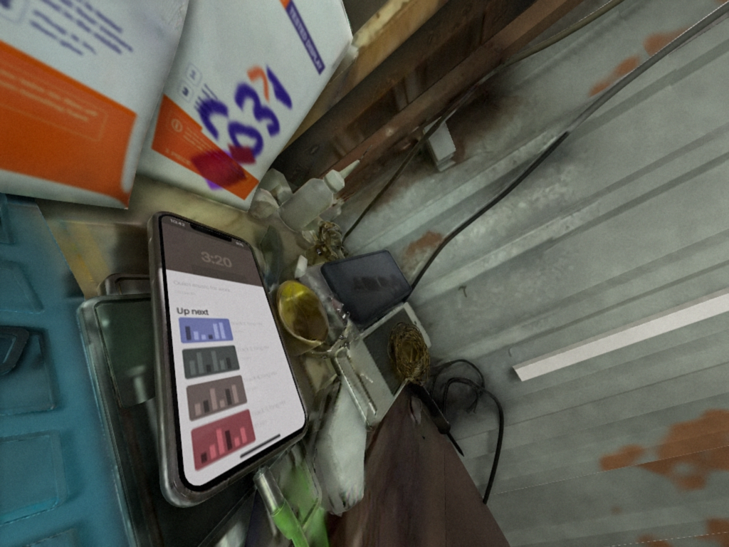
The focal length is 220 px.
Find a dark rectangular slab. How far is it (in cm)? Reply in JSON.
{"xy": [374, 290], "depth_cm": 28.1}
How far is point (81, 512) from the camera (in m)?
0.062
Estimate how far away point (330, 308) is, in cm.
22.5
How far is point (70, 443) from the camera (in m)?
0.066
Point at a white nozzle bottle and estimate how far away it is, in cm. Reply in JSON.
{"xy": [310, 199], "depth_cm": 25.0}
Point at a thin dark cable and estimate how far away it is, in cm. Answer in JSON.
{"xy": [458, 102], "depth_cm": 25.7}
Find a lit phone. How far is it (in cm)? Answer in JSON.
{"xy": [207, 310], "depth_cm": 10.8}
